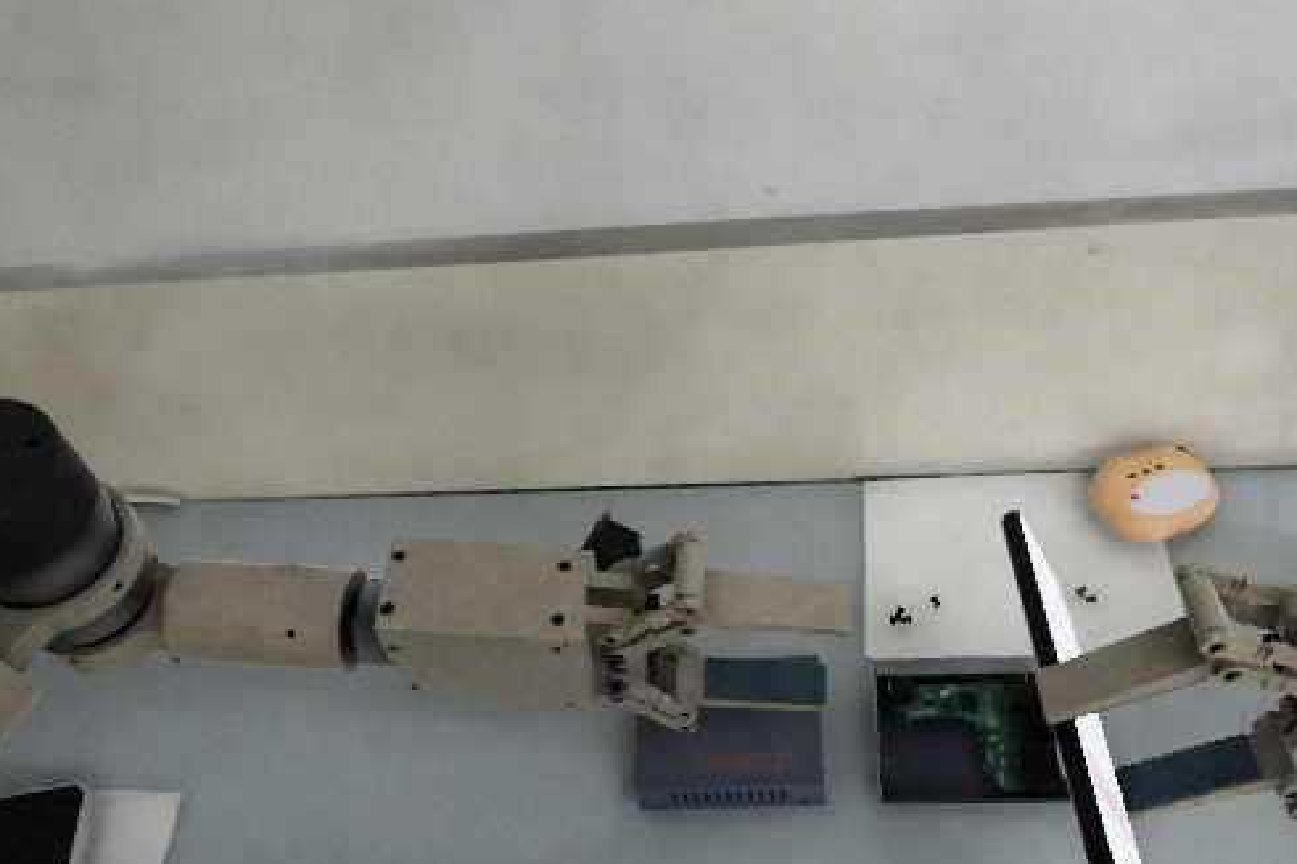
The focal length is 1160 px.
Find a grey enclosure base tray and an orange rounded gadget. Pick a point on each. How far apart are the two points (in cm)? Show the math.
Grey enclosure base tray: pixel (902, 749), depth ~ 60.2 cm
Orange rounded gadget: pixel (1182, 498), depth ~ 64.3 cm
Difference across the image ~ 20.7 cm
Depth difference = 64.3 - 60.2 = 4.1 cm
Straight-line distance = sqrt(difference across the image**2 + depth difference**2) = sqrt(20.7**2 + 4.1**2) = 21.1 cm
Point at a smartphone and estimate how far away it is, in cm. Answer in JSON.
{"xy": [1089, 793], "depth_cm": 39.2}
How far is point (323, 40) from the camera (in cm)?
52.0
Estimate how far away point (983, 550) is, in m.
0.67
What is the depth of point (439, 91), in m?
0.54
